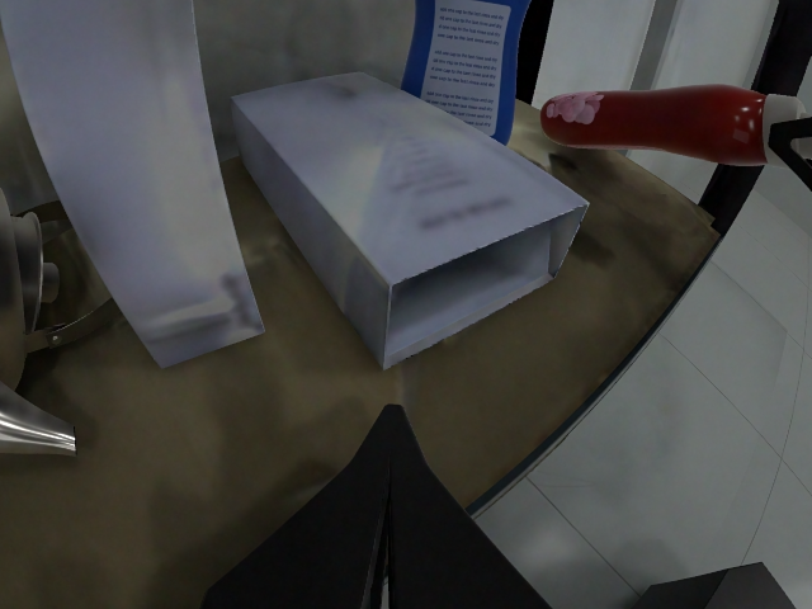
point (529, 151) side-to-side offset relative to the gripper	Right by 4 inches
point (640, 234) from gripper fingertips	9 inches
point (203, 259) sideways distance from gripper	Left by 3 inches
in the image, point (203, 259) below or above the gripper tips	Above
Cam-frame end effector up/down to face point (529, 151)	Up
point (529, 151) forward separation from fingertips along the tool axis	10 inches
